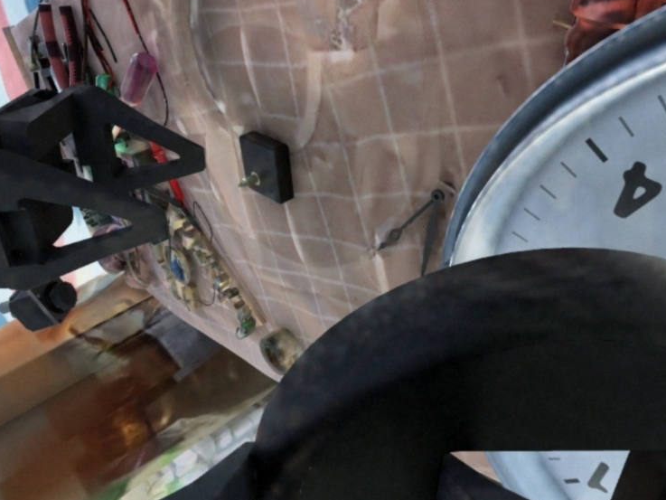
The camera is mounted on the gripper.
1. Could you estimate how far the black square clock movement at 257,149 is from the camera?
40.7 centimetres
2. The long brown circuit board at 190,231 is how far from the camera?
57.7 centimetres
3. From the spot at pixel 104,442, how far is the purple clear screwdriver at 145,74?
59.8 centimetres
